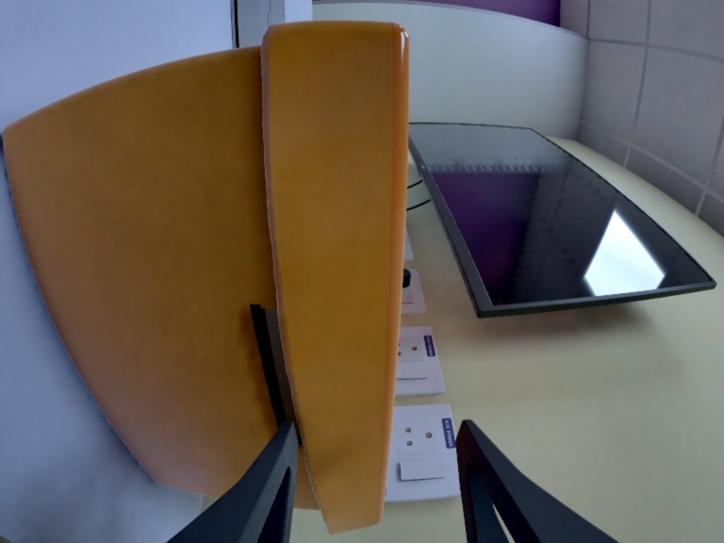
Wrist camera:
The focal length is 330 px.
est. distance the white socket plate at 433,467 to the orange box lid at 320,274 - 302 millimetres
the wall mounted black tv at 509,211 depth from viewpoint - 558 millimetres
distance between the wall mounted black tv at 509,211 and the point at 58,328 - 624 millimetres
